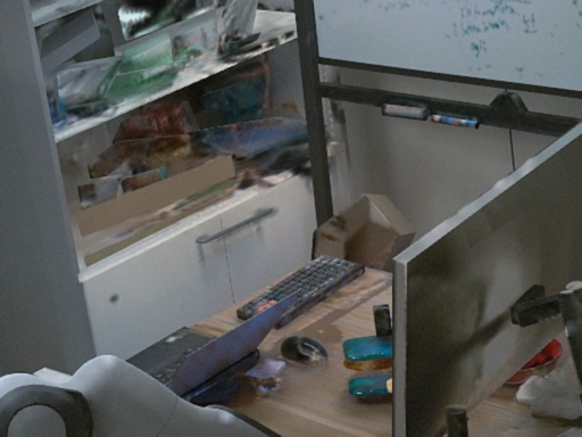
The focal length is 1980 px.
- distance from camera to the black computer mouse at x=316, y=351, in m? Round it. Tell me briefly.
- Somewhere near 3.8 meters.
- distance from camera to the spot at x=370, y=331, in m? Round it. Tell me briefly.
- Somewhere near 3.9 meters.
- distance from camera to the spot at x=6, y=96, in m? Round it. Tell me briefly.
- Somewhere near 4.7 meters.
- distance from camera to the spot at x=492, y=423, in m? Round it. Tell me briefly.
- Somewhere near 3.5 meters.
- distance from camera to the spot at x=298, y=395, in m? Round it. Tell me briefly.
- Somewhere near 3.7 meters.
